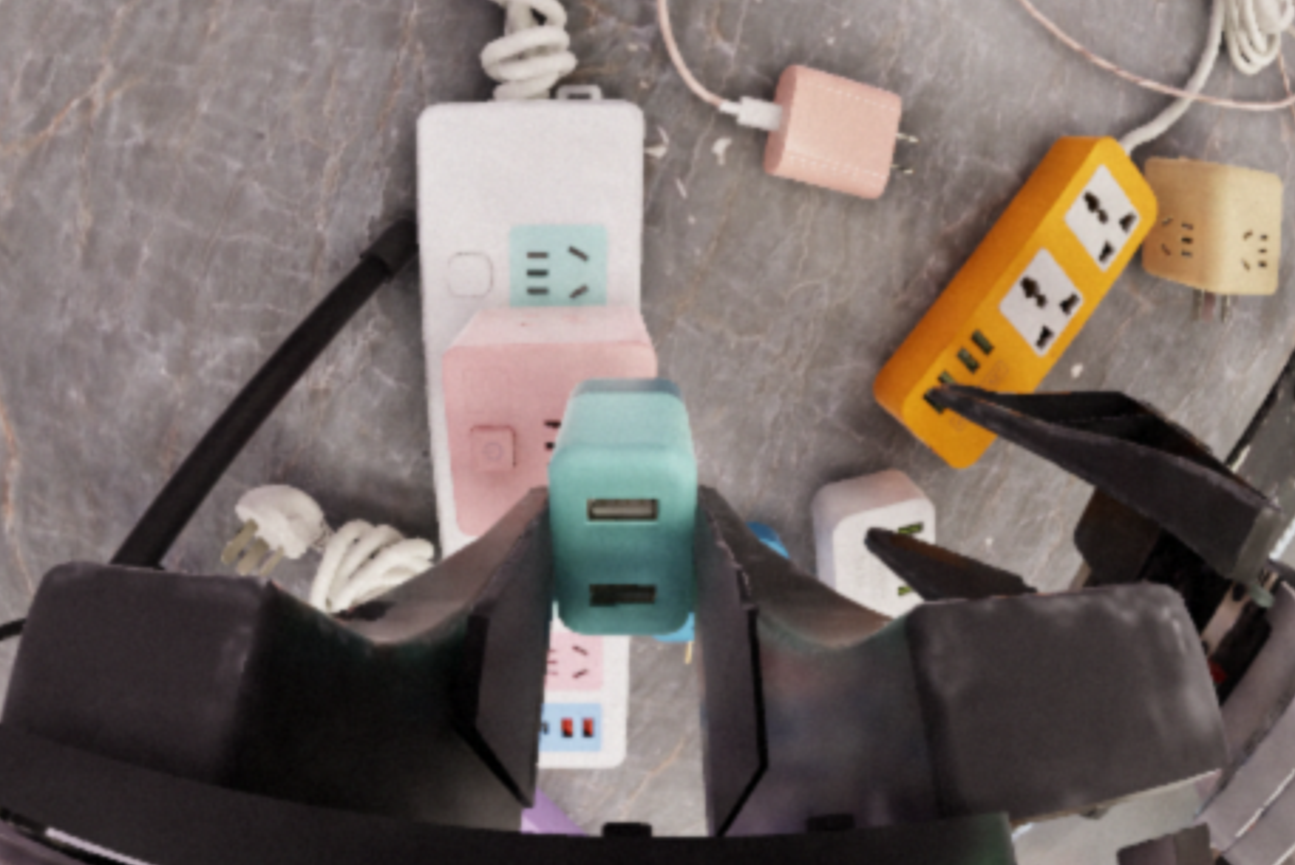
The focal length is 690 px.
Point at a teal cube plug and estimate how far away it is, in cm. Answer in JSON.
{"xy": [630, 432], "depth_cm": 12.5}
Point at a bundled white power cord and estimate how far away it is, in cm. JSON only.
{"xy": [1248, 24], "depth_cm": 18.5}
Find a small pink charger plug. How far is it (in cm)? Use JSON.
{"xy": [831, 148], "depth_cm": 22.0}
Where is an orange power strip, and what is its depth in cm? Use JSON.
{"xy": [1103, 216], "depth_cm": 22.8}
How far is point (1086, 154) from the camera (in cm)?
21.6
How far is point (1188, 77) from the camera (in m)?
0.222
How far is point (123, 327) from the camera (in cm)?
25.9
